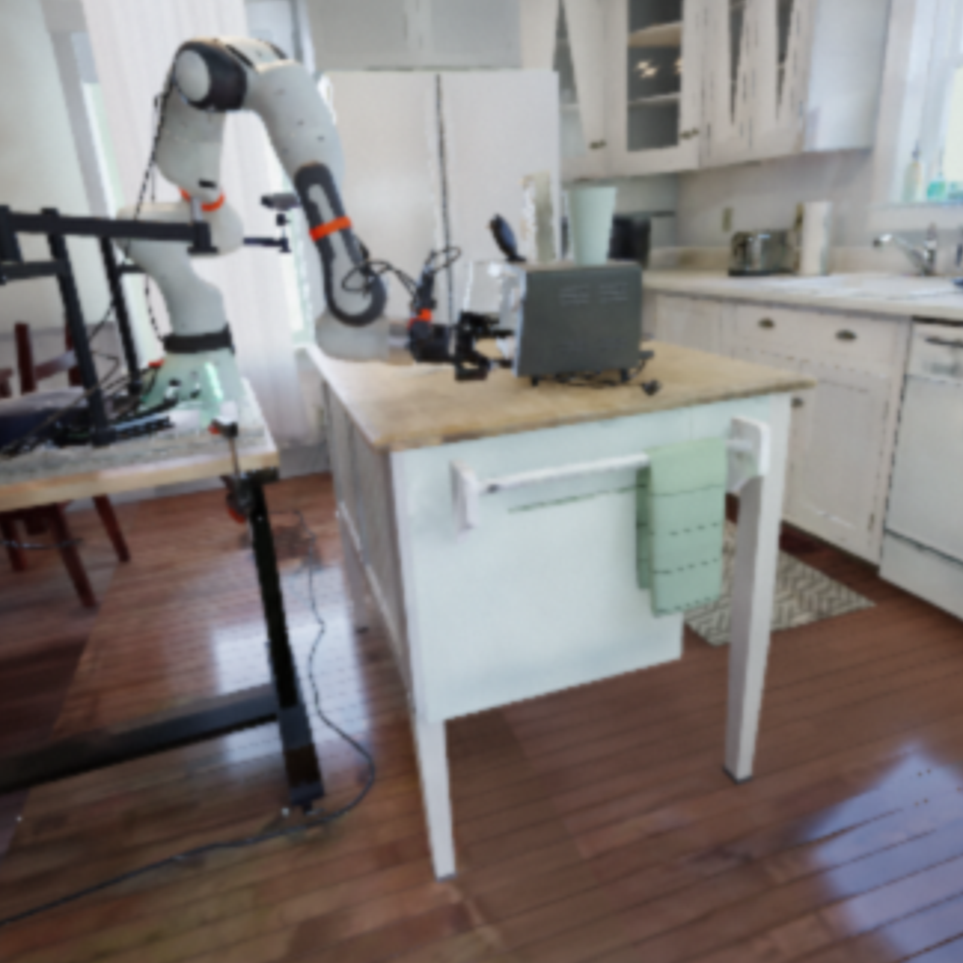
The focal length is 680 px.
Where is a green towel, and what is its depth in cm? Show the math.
Location: (694, 491)
Opposite edges: (682, 442), (682, 612)
Size in the image = 612 − 442 = 170 px
Physical size ≈ 29.8 cm
Depth = focal length × physical size / size in the image = 680 × 29.8 / 170 = 119.2 cm
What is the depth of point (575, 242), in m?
1.223
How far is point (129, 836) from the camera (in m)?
1.466
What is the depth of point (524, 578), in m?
1.166
